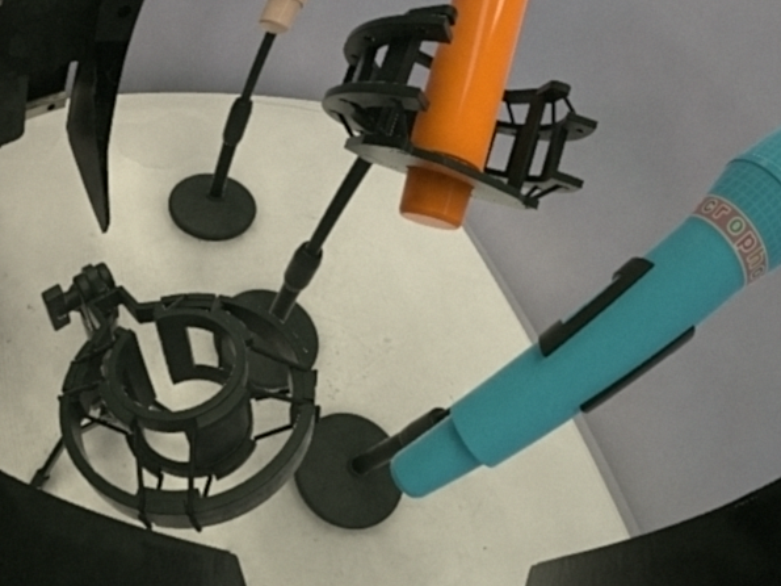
Query: Say the depth of the black tripod microphone stand at (122, 393). A rough figure will do. Spell it out.
Result: Ten centimetres
Query: Looking at this frame, how far are the fingertips from pixel (408, 471)? A rough figure will do. Spell it out.
Result: Eight centimetres
Query: Does the robot need to move its hand up or down, as its camera sees things, to point at the black tripod microphone stand at (122, 393)?
Result: Up
Query: What lateral offset do the fingertips have to make up to be aligned with the black tripod microphone stand at (122, 393)? A rough figure will do. Spell it out.
Result: Left: eight centimetres
